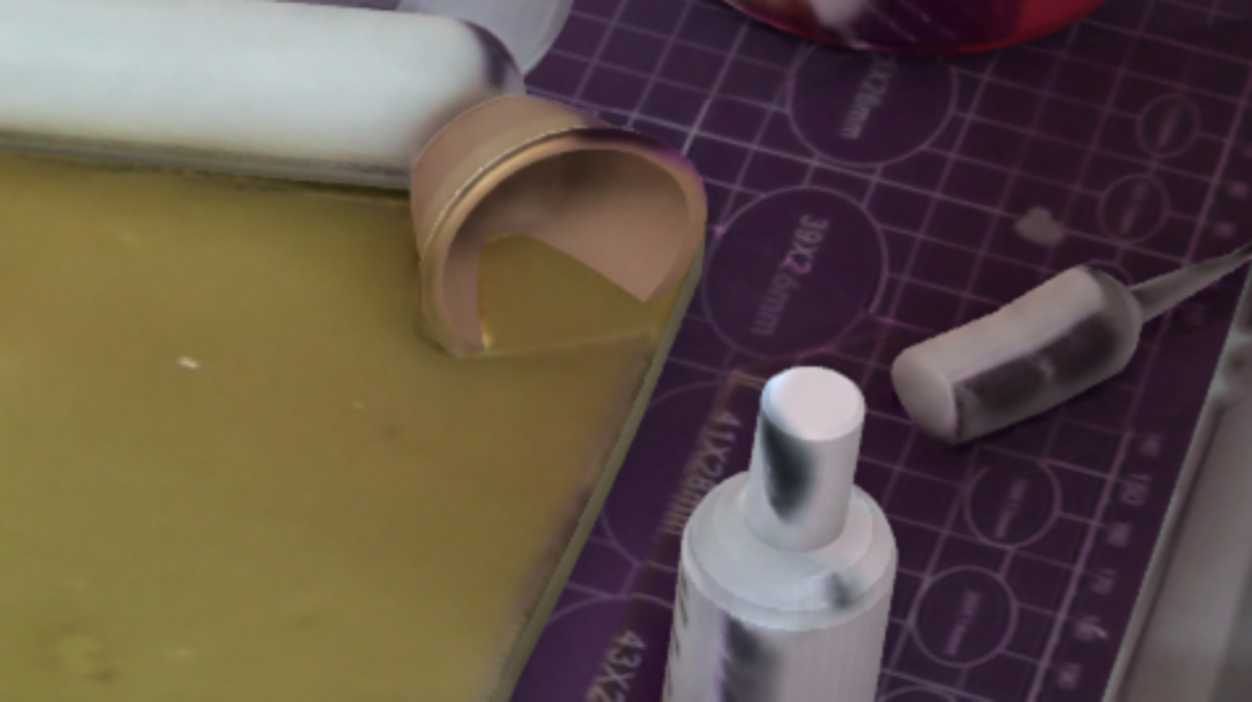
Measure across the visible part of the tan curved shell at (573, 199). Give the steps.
Physical span ≈ 4.4 cm
Edges: (416, 246), (691, 164)
Apparent span = √((691 - 416)² + (246 - 164)²) = 287 px
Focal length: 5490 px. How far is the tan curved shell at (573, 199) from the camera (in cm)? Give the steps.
Distance from the camera = focal length · physical span / apparent span = 5490 · 4.4 / 287 = 84.2 cm
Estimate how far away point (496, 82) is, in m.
0.828
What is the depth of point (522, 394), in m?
0.814
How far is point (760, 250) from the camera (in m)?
0.856
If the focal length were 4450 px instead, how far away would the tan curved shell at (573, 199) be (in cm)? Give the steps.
Distance from the camera = focal length · physical span / apparent span = 4450 · 4.4 / 287 = 68.2 cm
